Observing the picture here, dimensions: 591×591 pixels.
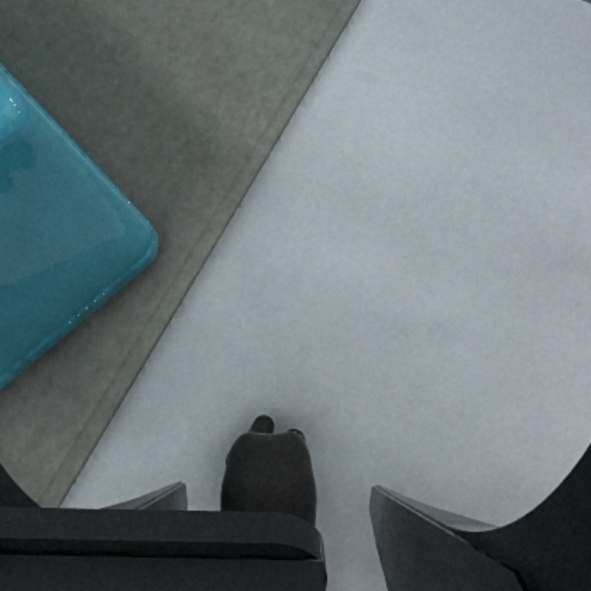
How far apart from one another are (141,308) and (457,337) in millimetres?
140

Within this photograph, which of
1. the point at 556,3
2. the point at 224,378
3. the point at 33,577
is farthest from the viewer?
the point at 556,3

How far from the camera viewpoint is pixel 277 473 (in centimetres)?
14.6

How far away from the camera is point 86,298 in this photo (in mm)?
179

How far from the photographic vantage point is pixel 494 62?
23.7cm

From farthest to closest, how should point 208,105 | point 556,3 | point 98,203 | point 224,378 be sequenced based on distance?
point 556,3, point 208,105, point 224,378, point 98,203

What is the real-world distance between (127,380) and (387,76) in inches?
7.72

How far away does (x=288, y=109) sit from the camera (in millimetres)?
220

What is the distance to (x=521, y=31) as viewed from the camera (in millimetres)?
243

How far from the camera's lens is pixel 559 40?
0.796 feet

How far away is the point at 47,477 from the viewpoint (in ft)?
0.57

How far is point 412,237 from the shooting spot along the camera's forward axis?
0.21 metres

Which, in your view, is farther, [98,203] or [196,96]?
[196,96]

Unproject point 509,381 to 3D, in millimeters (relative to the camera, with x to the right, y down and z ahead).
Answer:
(92, 37, 198)

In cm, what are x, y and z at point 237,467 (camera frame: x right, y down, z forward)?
(-2.0, 5.8, 15.0)

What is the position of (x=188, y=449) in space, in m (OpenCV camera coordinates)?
(-0.045, 0.064, 0.183)

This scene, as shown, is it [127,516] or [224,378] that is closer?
[127,516]

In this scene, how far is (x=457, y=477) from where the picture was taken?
0.19 meters

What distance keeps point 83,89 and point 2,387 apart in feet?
0.48

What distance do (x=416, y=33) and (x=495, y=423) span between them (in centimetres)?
20.1

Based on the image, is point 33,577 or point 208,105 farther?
point 208,105

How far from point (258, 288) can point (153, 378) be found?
61 millimetres

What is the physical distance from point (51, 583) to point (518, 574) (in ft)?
0.21
